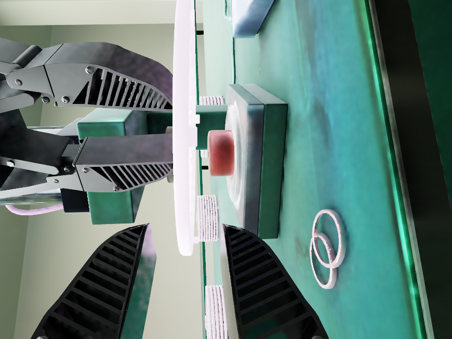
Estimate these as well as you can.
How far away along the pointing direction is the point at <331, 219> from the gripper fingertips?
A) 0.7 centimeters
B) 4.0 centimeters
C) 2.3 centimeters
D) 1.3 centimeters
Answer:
B
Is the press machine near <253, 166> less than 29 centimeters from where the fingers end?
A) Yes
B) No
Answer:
A
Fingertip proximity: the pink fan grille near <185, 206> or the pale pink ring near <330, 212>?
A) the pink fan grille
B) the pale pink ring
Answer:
A
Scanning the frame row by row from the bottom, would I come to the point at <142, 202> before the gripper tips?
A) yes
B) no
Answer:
B
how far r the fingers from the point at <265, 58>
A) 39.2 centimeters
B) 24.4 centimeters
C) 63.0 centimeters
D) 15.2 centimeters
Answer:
B
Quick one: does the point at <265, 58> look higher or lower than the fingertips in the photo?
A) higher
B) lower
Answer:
A
